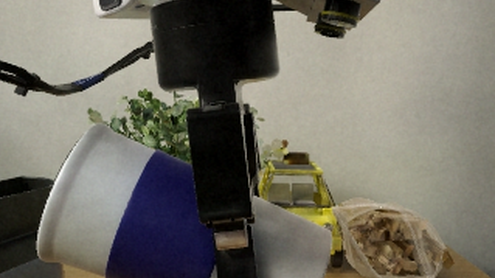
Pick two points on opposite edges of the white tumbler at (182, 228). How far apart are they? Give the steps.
True size ≈ 15.9 cm
Endpoints: (53, 185), (324, 276)
Apparent size = √((324 - 53)² + (276 - 185)²) = 286 px
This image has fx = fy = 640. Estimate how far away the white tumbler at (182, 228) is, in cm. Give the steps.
Depth = focal length · true size / apparent size = 640 · 15.9 / 286 = 35.6 cm
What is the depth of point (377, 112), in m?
1.036
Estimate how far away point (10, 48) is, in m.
1.004
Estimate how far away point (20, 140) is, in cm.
101.2
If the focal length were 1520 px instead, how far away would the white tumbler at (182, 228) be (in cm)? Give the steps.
Depth = focal length · true size / apparent size = 1520 · 15.9 / 286 = 84.5 cm
